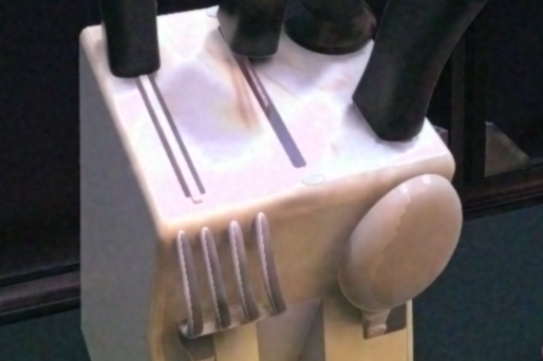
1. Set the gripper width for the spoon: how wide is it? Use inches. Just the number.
1.3
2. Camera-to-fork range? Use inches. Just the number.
6.4
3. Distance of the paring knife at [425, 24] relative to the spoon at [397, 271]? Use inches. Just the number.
2.0
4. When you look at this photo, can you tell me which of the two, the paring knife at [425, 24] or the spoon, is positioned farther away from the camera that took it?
spoon
